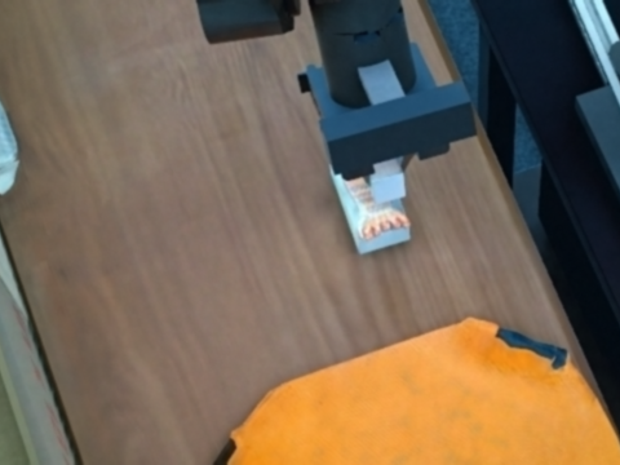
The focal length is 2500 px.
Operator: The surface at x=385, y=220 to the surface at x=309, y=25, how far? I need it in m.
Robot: 0.18 meters
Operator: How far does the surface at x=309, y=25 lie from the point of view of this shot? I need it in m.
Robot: 1.80 meters
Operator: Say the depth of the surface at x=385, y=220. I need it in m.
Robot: 1.70 meters
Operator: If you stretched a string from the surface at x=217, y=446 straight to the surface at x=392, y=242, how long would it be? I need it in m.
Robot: 0.19 meters
